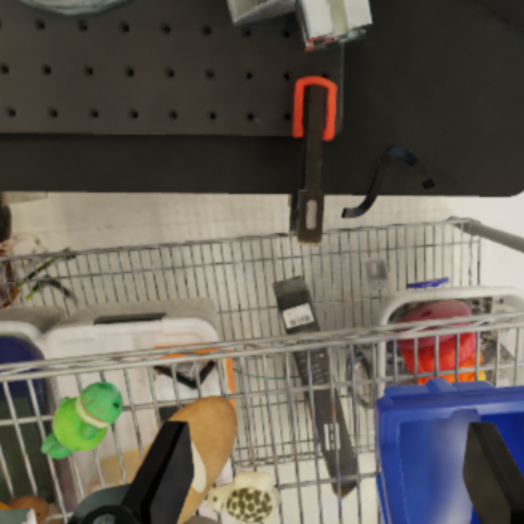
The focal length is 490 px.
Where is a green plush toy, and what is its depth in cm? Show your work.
Pixel: (72, 420)
Opposite edges: (55, 458), (107, 382)
Size in the image = sqrt((107 - 55)^2 + (458 - 382)^2) = 92 px
Real size: about 7.7 cm
Depth = focal length * real size / size in the image = 490 * 7.7 / 92 = 41.0 cm
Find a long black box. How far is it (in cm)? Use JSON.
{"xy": [287, 294], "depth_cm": 91.7}
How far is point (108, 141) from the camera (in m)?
0.342
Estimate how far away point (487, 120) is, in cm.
36.7
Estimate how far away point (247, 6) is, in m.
0.311
